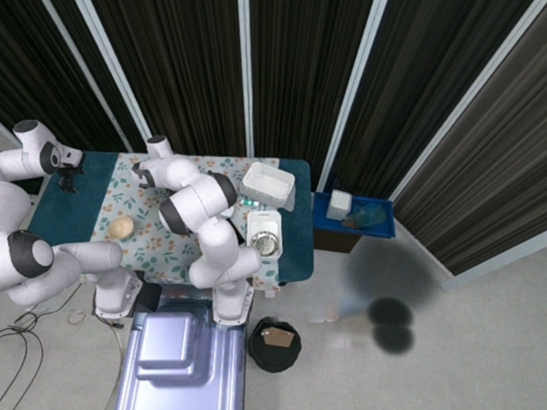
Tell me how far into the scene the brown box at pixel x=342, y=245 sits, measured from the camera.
about 2.1 m
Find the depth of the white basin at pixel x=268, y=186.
about 1.6 m
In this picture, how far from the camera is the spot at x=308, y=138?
about 1.9 m
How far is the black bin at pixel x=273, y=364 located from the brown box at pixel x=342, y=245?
about 0.9 m
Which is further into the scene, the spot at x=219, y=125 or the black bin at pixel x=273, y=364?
the spot at x=219, y=125
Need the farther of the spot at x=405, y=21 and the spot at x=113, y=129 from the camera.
the spot at x=113, y=129
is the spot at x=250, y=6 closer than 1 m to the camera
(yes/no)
no
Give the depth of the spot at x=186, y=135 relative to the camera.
about 2.0 m
